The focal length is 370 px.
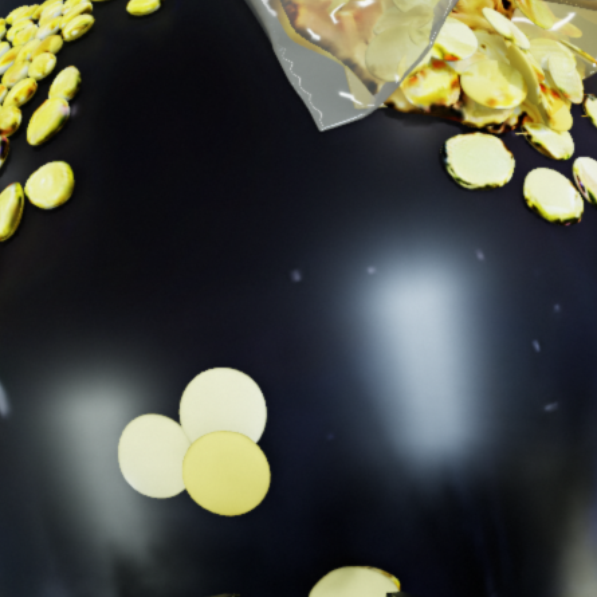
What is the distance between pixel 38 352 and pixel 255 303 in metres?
0.10

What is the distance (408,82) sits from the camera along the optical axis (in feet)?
0.46

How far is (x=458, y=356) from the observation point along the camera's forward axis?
0.13 meters

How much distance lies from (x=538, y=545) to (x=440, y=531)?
0.05 metres

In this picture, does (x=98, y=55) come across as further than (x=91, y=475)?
Yes

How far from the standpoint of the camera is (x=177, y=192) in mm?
153

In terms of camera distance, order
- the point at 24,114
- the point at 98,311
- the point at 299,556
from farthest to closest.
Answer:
the point at 24,114
the point at 98,311
the point at 299,556

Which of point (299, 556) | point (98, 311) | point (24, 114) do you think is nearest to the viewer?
point (299, 556)

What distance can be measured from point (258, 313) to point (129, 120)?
127mm

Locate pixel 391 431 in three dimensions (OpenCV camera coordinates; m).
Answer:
(0.033, 0.048, 0.126)

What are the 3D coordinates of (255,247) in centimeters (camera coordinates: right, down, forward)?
(-1.7, -2.0, 14.5)

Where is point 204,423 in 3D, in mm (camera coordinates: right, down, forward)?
(-34, 44, 125)

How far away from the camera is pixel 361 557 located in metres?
0.11

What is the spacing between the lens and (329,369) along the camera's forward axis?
0.13 meters

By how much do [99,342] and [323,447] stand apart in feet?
0.33

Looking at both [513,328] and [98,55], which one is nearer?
[513,328]

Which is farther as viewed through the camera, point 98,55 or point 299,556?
point 98,55

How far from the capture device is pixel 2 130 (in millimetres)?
162

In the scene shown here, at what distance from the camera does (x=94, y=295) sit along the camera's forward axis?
143mm

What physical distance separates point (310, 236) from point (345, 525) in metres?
0.11

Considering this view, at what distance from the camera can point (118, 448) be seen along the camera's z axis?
0.12 metres

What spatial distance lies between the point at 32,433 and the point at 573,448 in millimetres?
239

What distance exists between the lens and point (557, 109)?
15.4 centimetres
